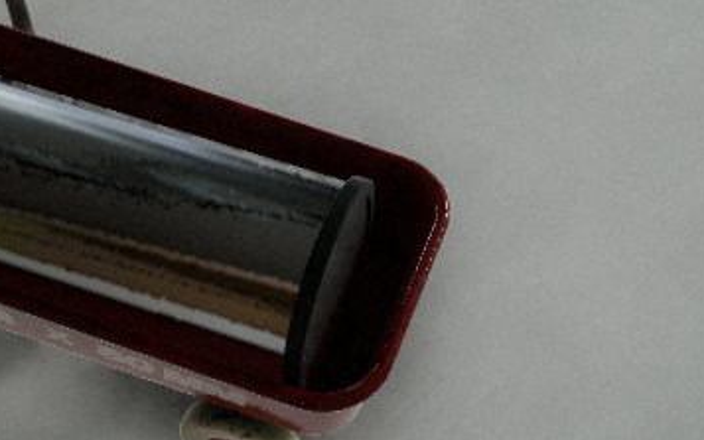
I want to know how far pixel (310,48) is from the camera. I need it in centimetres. 25.0 cm
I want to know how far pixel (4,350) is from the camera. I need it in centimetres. 19.7 cm
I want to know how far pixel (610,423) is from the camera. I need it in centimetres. 19.1 cm
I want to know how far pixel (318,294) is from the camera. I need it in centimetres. 14.2 cm
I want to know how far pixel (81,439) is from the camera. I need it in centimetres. 18.6 cm
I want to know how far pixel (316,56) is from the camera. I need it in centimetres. 24.8 cm
